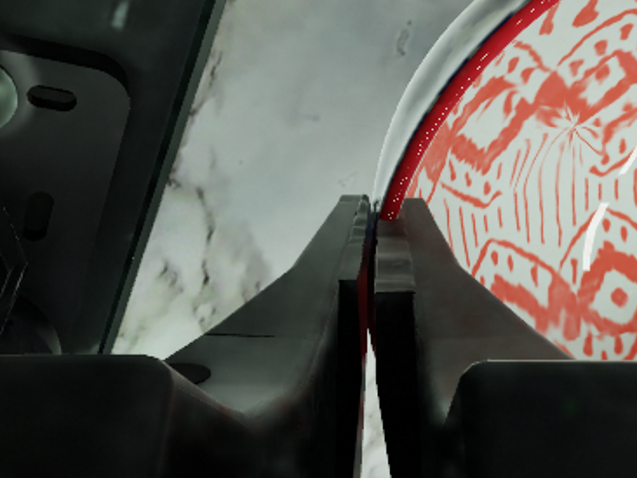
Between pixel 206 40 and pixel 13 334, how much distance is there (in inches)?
3.60

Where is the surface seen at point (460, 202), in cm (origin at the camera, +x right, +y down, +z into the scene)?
(3.0, -0.8, 18.1)

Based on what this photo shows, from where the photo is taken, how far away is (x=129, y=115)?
222 mm

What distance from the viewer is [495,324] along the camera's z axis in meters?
0.089

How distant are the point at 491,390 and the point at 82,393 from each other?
1.6 cm

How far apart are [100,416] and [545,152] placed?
16.4 cm

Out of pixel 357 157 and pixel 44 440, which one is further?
pixel 357 157

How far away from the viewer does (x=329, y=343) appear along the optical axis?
9.7cm

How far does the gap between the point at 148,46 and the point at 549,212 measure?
0.105m

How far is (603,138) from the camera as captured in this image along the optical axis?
18.7 cm

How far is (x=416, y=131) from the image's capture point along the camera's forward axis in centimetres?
12.3

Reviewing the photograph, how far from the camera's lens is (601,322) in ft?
0.642

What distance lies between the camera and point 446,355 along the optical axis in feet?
0.263

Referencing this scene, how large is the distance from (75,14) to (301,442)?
0.509 ft

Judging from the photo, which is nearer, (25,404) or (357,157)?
(25,404)

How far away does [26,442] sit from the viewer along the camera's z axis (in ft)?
0.113

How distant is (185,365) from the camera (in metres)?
0.079

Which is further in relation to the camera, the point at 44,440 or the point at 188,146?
the point at 188,146

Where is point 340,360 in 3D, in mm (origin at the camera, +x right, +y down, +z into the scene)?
(3, 14, 106)

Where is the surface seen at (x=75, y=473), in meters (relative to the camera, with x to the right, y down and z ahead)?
(-0.009, 0.008, 0.033)

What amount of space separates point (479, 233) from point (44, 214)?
11.5 cm
